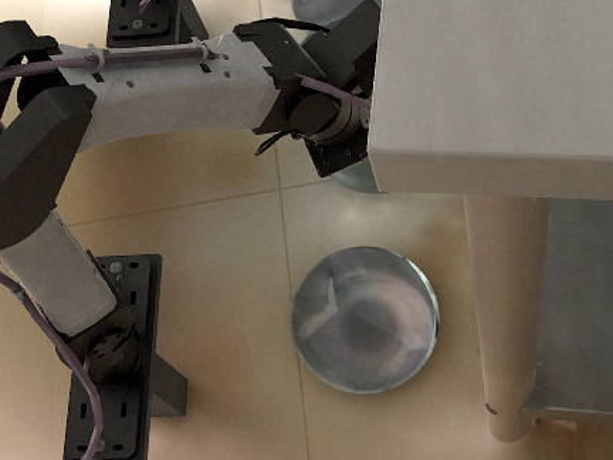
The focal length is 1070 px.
Query: Seen from the camera, which is farther off, the point at (434, 64) or the point at (369, 252)?
Result: the point at (369, 252)
Query: Distance from the point at (342, 41) to the shallow silver-grey dish located at (376, 314)? Roughly is fine. Say it as you would aloud.
Result: forty-four centimetres
Query: What's the distance from my viewpoint to the point at (410, 371)? Roughly is fine. Say it as you would aloud.
Result: one hundred eighteen centimetres
Query: Depth-wise, the point at (31, 259) or the shallow silver-grey dish located at (376, 314): which comes first?
Result: the point at (31, 259)
Query: I want to know how far the point at (31, 259) is from the point at (410, 371). Roughly is fine. Say it as you would aloud.
Result: fifty-one centimetres
Query: The point at (585, 216) vs the point at (342, 41): is the first one nearer the camera? (yes/no)
Result: no
Query: Say whether the point at (606, 2) is located less than 29 centimetres from the camera that shot this. (yes/no)
Result: no
